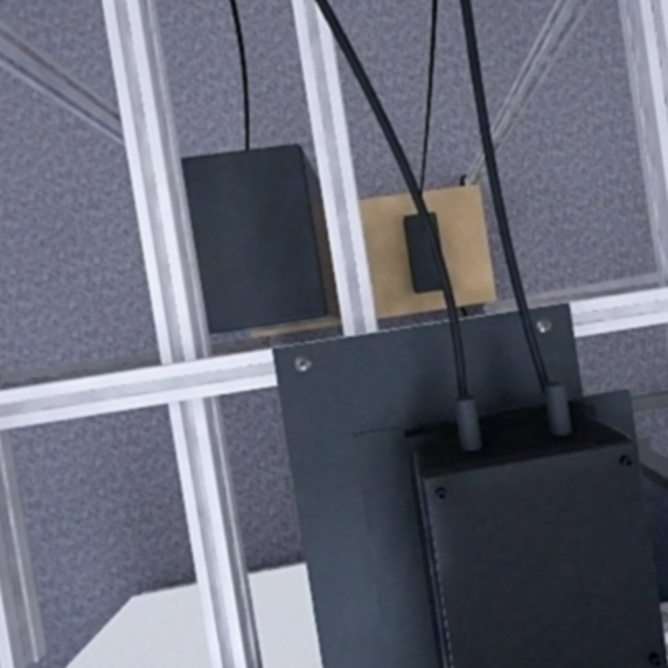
closer to camera (the spot at (583, 43) vs the spot at (507, 526)) ... the spot at (507, 526)
camera range to the spot at (25, 495) ... 93.5 centimetres
the spot at (362, 385) vs the spot at (81, 241) farther ... the spot at (81, 241)
which nearer the spot at (141, 614) vs the spot at (568, 360) ... the spot at (568, 360)
Distance (the spot at (568, 360), the spot at (583, 43)) ... 91.4 centimetres
